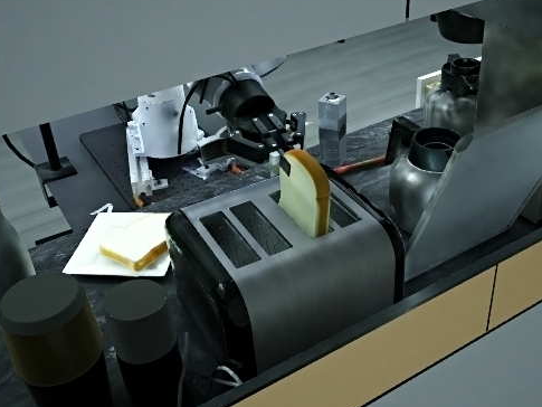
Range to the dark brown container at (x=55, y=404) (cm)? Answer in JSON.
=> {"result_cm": 81.3}
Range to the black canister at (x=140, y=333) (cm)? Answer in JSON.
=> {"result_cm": 79.2}
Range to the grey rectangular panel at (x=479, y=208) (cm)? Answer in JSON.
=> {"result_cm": 98.5}
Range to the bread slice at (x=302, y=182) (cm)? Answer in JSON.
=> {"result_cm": 85.8}
